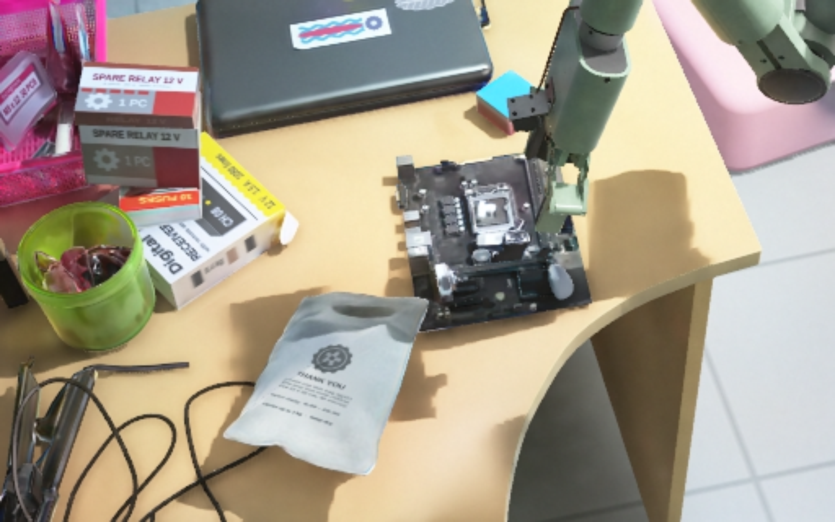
Need depth of the pale blue-white bag at pixel 326,345 from the camera.
1. 1 foot 2. 7 feet 3. 2 feet 4. 4 feet
4
